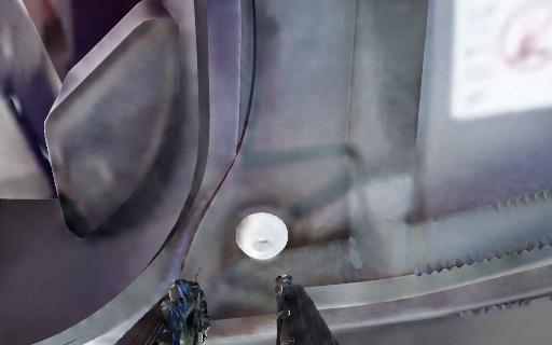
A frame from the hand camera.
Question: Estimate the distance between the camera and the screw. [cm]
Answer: 10.4cm

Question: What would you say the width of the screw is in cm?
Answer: 1.1cm

